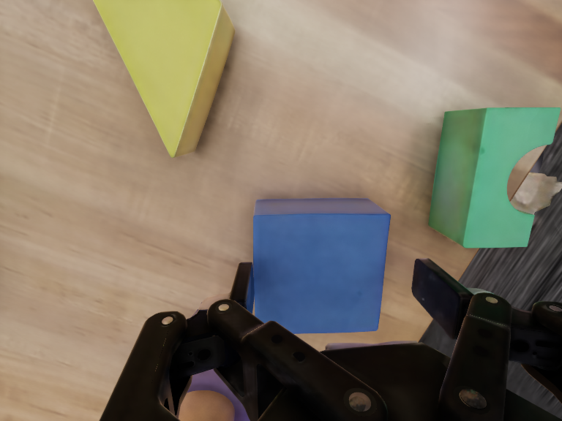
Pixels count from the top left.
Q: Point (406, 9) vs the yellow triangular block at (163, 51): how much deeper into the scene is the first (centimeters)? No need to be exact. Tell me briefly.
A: Roughly 3 cm farther from the camera.
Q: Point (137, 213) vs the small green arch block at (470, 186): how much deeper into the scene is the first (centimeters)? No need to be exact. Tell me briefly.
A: Roughly 3 cm farther from the camera.
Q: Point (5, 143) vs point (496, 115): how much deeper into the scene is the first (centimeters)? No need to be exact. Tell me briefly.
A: Roughly 3 cm farther from the camera.
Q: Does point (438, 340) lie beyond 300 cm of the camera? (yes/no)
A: No
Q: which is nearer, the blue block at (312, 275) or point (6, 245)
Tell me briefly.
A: Looks like the blue block at (312, 275).
